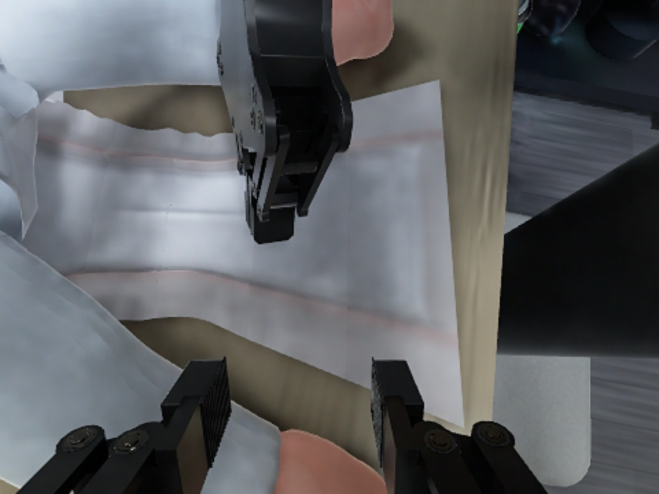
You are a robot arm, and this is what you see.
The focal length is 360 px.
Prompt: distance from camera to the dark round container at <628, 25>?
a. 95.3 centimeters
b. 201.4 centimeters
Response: a

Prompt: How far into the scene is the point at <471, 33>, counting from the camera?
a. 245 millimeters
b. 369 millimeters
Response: a

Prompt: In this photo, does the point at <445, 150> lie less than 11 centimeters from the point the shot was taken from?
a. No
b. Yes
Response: a

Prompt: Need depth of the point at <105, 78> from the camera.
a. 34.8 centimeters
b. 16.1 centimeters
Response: b

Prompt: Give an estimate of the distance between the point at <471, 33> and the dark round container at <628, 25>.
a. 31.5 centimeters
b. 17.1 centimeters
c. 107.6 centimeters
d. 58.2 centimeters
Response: c

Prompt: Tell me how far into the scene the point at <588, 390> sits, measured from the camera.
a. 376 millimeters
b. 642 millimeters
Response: b

